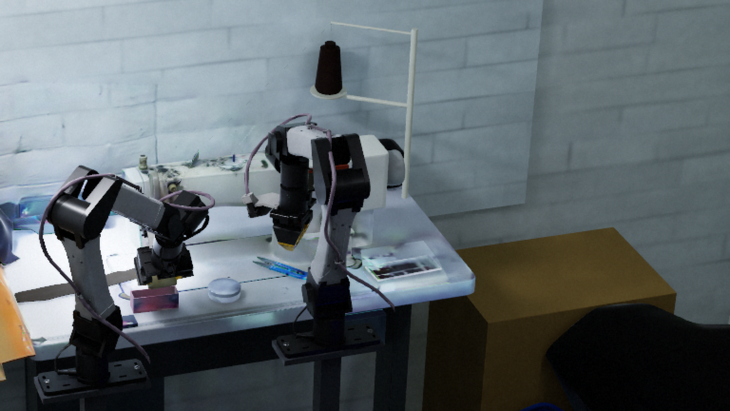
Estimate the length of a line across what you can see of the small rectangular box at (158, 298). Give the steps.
Physical size ≈ 9.8 cm
Edges: (130, 302), (178, 296)
Size in the image = sqrt((178 - 130)^2 + (302 - 296)^2) = 48 px
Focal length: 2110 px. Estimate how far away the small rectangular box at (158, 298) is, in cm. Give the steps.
Depth = focal length * physical size / size in the image = 2110 * 9.8 / 48 = 430.8 cm
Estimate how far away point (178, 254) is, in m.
4.120
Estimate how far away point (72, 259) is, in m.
3.870
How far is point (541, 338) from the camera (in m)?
4.662
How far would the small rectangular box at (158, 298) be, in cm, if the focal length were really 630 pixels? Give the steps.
Depth = focal length * physical size / size in the image = 630 * 9.8 / 48 = 128.6 cm
